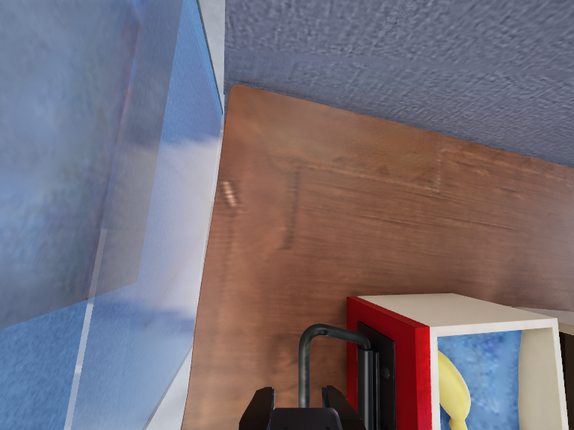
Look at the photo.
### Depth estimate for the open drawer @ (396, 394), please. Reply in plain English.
It's roughly 161 millimetres from the lens.

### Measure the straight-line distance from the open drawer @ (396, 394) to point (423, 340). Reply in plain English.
approx 45 millimetres

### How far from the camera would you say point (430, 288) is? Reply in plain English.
It's 255 millimetres away.

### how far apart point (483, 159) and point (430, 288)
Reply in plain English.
Approximately 168 millimetres.

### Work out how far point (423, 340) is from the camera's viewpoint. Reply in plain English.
The camera is 149 millimetres from point (423, 340).

